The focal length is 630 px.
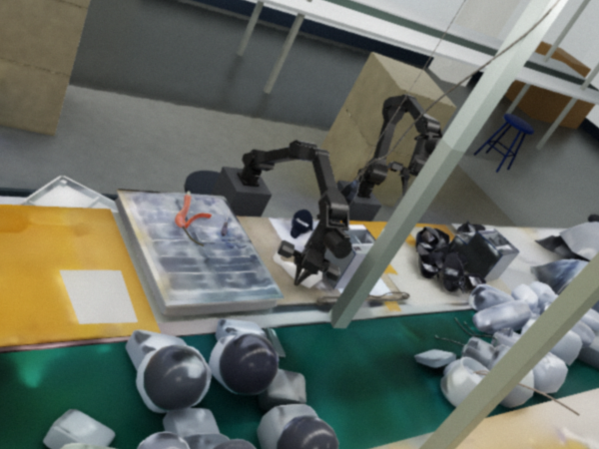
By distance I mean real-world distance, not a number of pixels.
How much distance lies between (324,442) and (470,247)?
129.1cm

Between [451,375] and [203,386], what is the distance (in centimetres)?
77.2

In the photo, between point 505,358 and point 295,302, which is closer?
point 505,358

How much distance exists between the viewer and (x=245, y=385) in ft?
4.302

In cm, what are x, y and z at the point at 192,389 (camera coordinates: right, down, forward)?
(-20.7, 31.8, 120.3)

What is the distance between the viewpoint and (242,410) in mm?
1391

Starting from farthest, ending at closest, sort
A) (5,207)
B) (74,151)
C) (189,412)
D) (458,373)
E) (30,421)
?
1. (74,151)
2. (458,373)
3. (5,207)
4. (189,412)
5. (30,421)

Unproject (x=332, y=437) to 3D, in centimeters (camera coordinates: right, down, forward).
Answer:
(6.6, 42.2, 123.6)

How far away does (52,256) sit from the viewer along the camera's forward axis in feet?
4.892

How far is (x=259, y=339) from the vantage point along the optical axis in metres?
1.348

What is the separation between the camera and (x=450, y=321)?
2.039 meters

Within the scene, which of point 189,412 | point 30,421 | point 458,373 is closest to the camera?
point 30,421

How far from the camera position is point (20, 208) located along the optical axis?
157.4 cm

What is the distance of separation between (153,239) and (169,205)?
17.6 cm

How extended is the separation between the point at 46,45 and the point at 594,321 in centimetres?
260.2

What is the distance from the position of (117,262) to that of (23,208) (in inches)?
10.87

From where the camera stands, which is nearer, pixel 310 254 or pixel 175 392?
pixel 175 392

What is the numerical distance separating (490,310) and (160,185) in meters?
1.884

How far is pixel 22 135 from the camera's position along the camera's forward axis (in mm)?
3106

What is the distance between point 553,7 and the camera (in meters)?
1.275

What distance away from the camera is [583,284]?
3.923ft

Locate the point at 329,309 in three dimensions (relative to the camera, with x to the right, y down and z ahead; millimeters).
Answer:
(88, 246, 1802)
